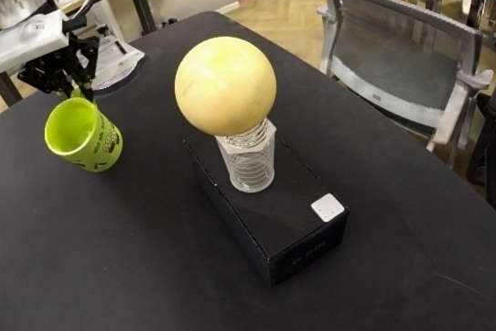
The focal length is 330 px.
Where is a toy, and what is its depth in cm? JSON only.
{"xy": [221, 77], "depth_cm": 20.0}
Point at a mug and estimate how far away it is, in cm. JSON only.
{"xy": [76, 115], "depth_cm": 48.0}
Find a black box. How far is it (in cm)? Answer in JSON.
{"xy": [277, 225], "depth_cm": 32.1}
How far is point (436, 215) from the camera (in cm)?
35.6
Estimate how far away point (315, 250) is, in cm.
33.7
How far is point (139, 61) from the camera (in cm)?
72.5
